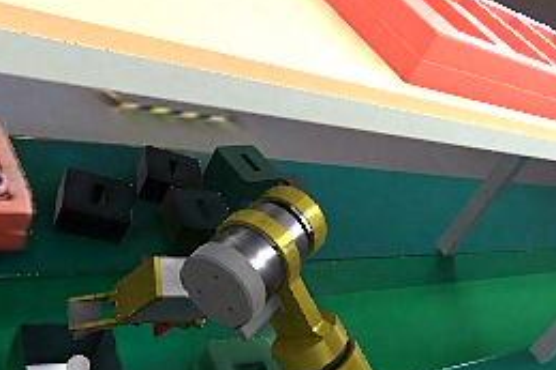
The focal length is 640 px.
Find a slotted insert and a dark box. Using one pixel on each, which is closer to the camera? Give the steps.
Slotted insert: pixel (174, 172), depth ≈ 121.5 cm
Dark box: pixel (103, 353), depth ≈ 80.9 cm
Comparison: 80.9 < 121.5
Answer: dark box
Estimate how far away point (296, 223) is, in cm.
48.4
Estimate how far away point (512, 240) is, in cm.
186.2
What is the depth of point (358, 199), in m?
1.565
